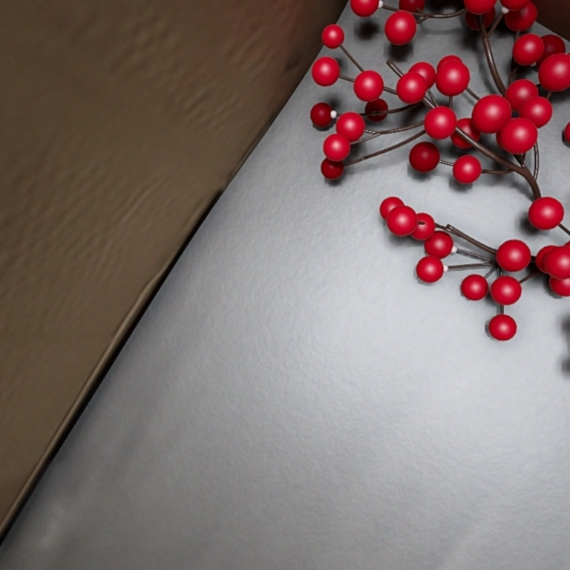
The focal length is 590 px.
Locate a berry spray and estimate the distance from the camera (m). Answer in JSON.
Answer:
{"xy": [525, 12], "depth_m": 0.286}

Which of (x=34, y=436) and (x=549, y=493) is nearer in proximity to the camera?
(x=549, y=493)

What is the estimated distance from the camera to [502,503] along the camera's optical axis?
289 millimetres

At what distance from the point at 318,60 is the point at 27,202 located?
14.4 centimetres

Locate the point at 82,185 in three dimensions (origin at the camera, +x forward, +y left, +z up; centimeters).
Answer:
(23.3, 8.0, 3.9)

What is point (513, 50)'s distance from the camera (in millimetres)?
277

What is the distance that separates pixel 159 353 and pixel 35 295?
4.00 inches

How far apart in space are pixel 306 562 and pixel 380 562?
1.52 inches

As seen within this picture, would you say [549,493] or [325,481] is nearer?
[549,493]

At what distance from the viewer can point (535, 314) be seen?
29.1 cm

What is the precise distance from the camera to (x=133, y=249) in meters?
0.292

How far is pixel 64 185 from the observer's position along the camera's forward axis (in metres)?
0.224

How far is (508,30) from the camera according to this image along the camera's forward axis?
302 mm

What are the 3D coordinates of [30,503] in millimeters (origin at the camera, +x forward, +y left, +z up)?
(352, 152, -131)

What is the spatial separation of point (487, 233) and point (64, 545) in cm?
29.6

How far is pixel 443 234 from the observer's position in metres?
0.292

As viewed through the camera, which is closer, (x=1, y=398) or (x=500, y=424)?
(x=1, y=398)

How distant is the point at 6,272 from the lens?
22.5cm
